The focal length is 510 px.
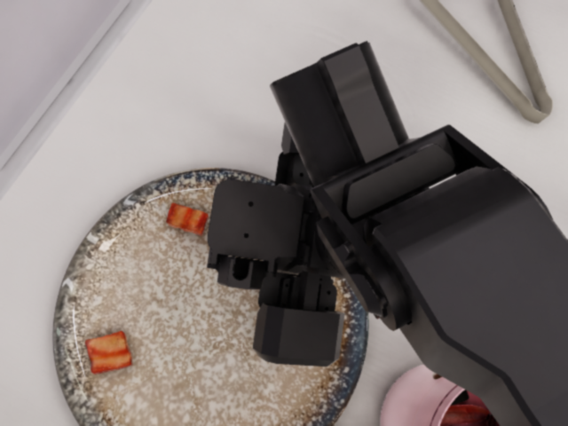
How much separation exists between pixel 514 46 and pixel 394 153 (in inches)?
15.44

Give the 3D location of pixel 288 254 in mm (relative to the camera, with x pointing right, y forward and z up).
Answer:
(3, 318, -26)

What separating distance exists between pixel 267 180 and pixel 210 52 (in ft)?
0.554

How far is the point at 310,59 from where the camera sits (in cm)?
54.1

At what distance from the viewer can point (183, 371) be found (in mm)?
443

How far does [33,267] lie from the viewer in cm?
48.1

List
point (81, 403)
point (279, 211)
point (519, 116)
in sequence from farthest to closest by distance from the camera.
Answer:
point (519, 116) > point (81, 403) > point (279, 211)

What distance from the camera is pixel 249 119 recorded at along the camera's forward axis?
522 mm

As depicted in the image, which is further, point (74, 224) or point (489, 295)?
point (74, 224)

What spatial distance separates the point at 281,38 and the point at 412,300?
16.69 inches

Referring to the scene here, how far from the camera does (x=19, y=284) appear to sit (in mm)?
476

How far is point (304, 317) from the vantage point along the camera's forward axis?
1.157ft

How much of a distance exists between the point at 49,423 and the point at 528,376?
418 millimetres

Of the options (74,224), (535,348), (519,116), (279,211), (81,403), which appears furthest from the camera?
(519,116)

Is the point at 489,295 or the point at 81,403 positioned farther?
the point at 81,403

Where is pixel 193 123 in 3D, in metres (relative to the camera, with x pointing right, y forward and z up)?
(-0.093, 0.520, 0.092)

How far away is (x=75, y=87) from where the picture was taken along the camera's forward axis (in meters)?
0.545

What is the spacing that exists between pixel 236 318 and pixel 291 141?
0.179m

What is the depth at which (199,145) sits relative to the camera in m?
0.514

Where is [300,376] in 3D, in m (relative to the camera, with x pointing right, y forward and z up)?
(0.014, 0.443, -0.143)

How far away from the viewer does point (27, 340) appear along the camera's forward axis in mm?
463

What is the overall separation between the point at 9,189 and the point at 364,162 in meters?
0.406

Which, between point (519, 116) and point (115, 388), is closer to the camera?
point (115, 388)
